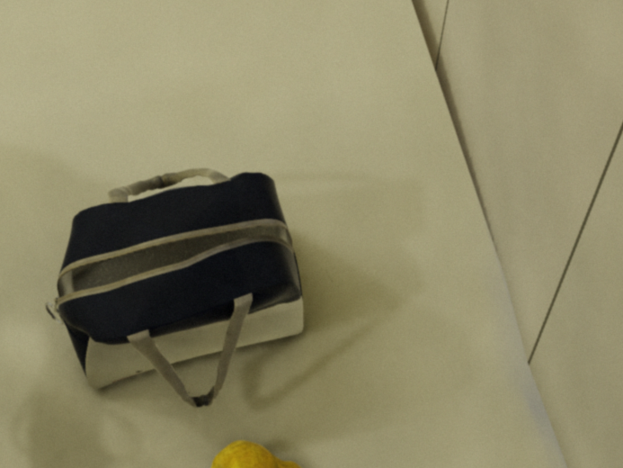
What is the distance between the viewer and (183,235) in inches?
61.46

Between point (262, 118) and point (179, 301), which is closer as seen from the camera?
point (179, 301)

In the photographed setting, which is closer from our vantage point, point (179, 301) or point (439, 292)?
point (179, 301)

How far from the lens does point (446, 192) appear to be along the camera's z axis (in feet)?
5.977

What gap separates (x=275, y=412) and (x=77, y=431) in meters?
0.206

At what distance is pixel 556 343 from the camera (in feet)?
5.274

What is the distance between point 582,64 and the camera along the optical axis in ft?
4.452

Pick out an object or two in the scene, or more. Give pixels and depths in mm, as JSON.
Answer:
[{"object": "dark blue lunch bag", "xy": [160, 264], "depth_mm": 1763}]

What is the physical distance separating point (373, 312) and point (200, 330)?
0.684 ft

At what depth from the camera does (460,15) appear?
5.850ft

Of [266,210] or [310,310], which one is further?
[310,310]

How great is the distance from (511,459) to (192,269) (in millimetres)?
405

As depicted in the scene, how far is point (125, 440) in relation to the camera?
66.38 inches

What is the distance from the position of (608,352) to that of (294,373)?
15.46 inches

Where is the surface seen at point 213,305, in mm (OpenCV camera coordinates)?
(-93, 68, 1551)

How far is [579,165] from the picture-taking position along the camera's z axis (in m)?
1.414

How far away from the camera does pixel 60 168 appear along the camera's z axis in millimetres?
1823

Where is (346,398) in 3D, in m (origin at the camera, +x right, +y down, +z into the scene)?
(0.037, 0.173, 1.712)
